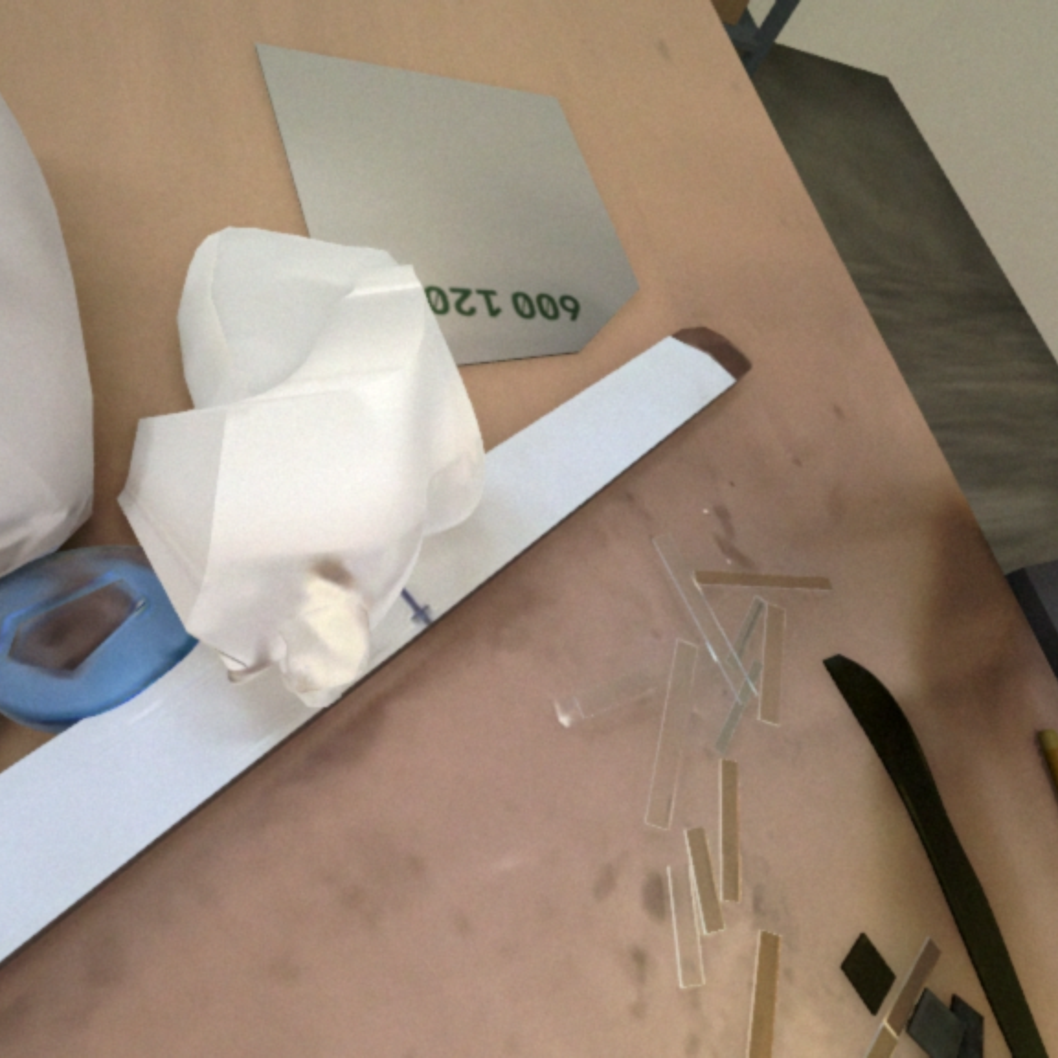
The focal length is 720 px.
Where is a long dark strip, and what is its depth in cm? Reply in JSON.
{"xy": [1022, 1040], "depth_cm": 36.5}
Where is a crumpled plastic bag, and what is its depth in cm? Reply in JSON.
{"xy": [311, 337], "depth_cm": 30.4}
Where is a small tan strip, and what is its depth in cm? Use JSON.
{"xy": [700, 871], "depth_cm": 33.3}
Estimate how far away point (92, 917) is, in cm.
24.2
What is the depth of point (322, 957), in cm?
26.3
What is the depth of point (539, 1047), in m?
0.279
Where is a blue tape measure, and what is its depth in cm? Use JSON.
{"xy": [96, 614], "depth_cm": 25.2}
